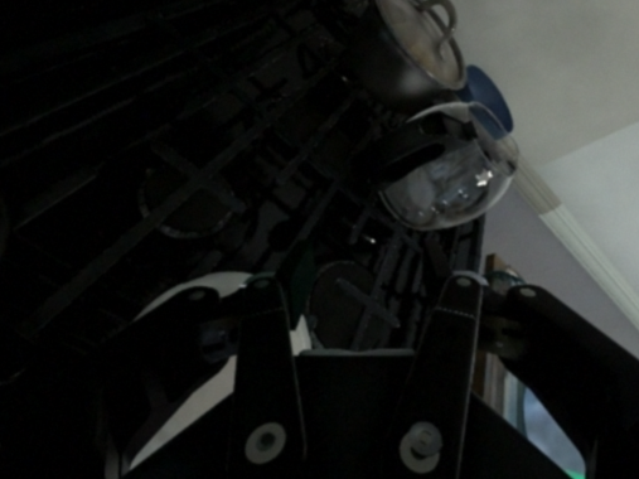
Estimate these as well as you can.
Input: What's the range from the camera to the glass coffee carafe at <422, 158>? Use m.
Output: 0.292 m
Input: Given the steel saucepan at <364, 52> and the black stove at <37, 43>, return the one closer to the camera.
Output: the black stove
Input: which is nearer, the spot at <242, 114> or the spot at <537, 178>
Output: the spot at <242, 114>
